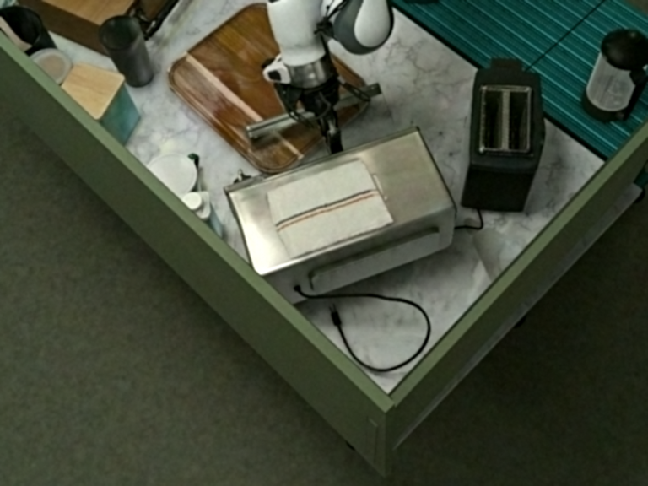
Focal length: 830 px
The distance separating the dark gray cup at column 137, row 71 and the silver toaster oven at column 364, row 134 is roughly 0.5 metres.
Relative to the camera, the black toaster at column 495, row 153 sits at a depth of 1.5 metres.
Measured from the camera, the folded white striped cloth at column 353, row 203 is 1.5 metres away.
From the camera's viewpoint, the closer of pixel column 316, row 182 and the dark gray cup at column 137, row 71 is pixel column 316, row 182.
Of pixel column 647, row 166 and the silver toaster oven at column 364, row 134, the lower depth value goes to the silver toaster oven at column 364, row 134.
